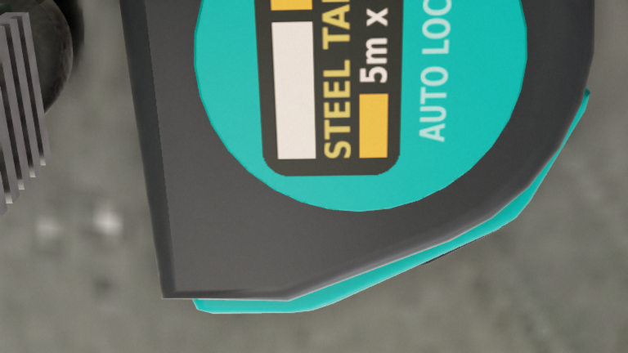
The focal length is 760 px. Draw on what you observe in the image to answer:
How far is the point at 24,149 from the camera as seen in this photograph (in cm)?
10.2

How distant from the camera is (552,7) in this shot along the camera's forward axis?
0.354 ft

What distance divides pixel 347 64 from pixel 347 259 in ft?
0.108

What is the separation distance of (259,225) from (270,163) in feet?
0.037

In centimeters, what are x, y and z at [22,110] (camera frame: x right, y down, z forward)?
(-3.9, -0.9, 10.2)

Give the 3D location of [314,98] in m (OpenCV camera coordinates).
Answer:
(0.000, -0.012, 0.113)

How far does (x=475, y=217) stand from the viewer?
0.400 ft

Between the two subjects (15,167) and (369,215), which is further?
(369,215)

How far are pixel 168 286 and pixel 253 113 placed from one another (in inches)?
1.38

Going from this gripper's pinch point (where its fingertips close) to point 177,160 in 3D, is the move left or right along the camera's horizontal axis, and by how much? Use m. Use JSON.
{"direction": "left", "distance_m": 0.026}

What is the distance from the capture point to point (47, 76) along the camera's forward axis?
0.459 feet

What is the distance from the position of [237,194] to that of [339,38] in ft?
0.098

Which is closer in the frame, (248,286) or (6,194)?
(6,194)

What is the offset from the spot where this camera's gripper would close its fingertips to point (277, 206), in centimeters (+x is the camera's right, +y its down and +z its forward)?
(-1.1, 2.3, 0.1)

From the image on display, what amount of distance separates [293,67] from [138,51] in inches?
0.91

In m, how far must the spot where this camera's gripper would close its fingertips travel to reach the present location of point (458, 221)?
0.032

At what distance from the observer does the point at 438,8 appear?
4.24 inches

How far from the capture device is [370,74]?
0.367 ft

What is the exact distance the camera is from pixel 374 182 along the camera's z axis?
119 mm

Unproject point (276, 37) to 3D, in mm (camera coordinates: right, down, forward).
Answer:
(-5, -20, 110)

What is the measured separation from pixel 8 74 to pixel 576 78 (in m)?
0.080

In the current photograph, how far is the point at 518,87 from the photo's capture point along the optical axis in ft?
0.368

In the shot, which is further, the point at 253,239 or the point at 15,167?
the point at 253,239

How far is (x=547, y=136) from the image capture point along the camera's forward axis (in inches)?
4.57
